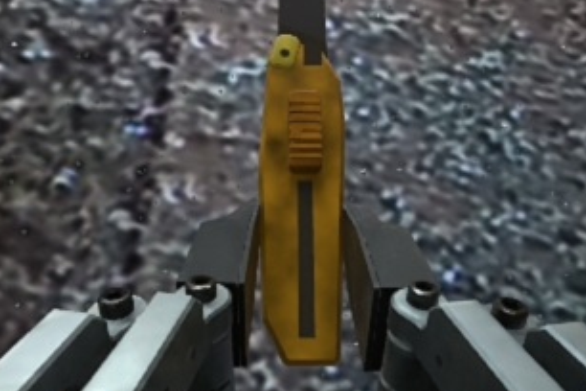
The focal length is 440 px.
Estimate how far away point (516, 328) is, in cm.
6.8
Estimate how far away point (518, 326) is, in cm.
6.8
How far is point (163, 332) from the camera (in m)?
0.06
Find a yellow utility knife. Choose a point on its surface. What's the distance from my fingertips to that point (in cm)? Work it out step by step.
Where the fingertips would meet: pixel (300, 207), depth ~ 13.9 cm
Yellow utility knife: pixel (316, 102), depth ~ 13.1 cm
Ahead = object depth - fingertip depth = 13.1 - 13.9 = -0.8 cm
Right of the fingertips ~ 0.5 cm
Down from the fingertips ~ -3.1 cm
Distance = sqrt(ahead**2 + right**2 + down**2) = sqrt((-0.8)**2 + 0.5**2 + (-3.1)**2) = 3.2 cm
